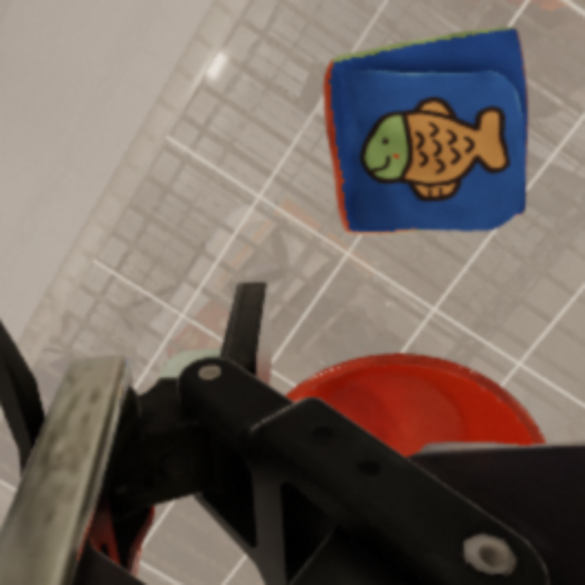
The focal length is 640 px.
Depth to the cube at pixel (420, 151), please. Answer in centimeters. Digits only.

24.7

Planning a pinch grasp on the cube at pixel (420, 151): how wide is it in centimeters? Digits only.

7.7

